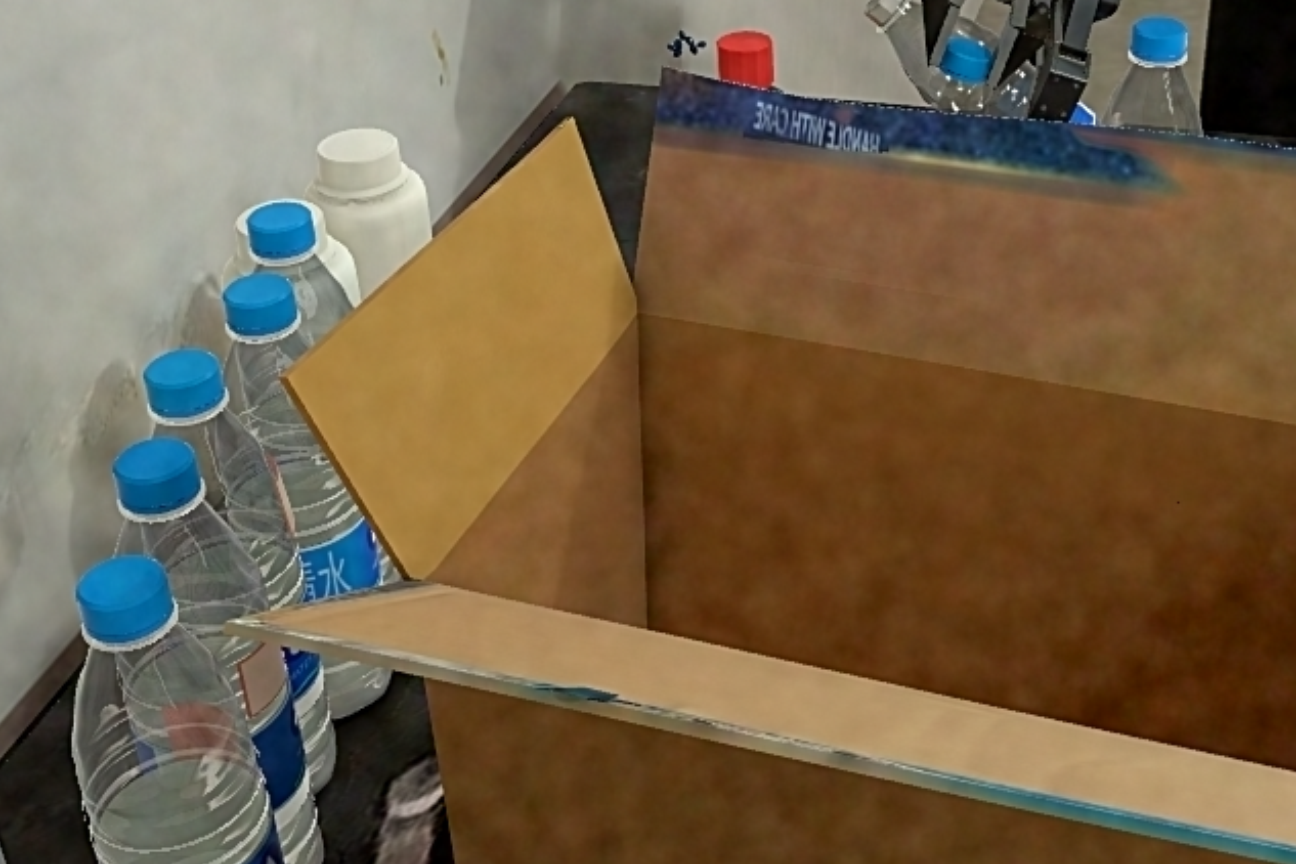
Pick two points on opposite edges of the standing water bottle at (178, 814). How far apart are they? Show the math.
True size ≈ 6.2 cm
Edges: (90, 838), (266, 791)
Apparent size = √((266 - 90)² + (838 - 791)²) = 182 px
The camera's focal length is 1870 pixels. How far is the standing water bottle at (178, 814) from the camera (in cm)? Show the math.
Depth = focal length · true size / apparent size = 1870 · 6.2 / 182 = 63.7 cm
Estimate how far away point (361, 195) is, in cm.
99.3
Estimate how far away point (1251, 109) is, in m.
1.726
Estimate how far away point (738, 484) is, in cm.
78.2
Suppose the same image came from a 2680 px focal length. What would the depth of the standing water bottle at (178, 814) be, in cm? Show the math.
Depth = focal length · true size / apparent size = 2680 · 6.2 / 182 = 91.3 cm
